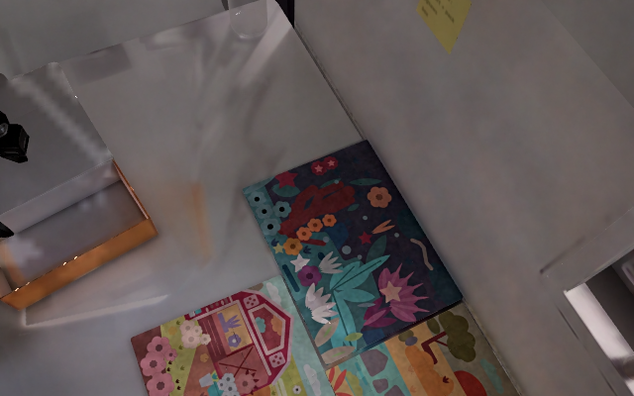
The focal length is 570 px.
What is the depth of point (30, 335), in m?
0.801
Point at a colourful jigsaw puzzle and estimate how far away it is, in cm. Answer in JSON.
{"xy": [225, 356], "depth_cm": 79.7}
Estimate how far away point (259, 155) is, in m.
0.947
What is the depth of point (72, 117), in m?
0.858
